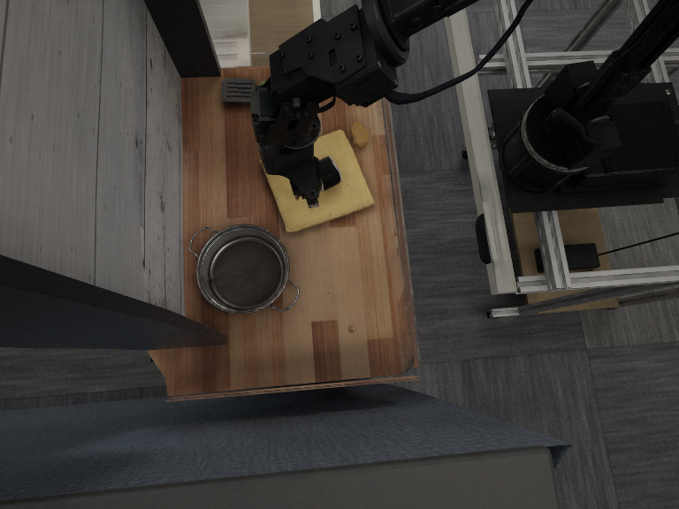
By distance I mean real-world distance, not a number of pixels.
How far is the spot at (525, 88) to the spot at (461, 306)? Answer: ~0.650 metres
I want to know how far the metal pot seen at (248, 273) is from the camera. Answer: ~0.501 metres
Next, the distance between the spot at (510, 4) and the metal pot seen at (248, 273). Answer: ~0.514 metres
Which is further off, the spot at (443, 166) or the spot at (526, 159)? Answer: The spot at (443, 166)
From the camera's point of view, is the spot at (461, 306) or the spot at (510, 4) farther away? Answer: The spot at (461, 306)
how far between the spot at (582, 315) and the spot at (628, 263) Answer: ~0.201 metres
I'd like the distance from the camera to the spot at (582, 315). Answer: ~1.128 metres
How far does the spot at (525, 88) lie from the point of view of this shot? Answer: ~0.573 metres
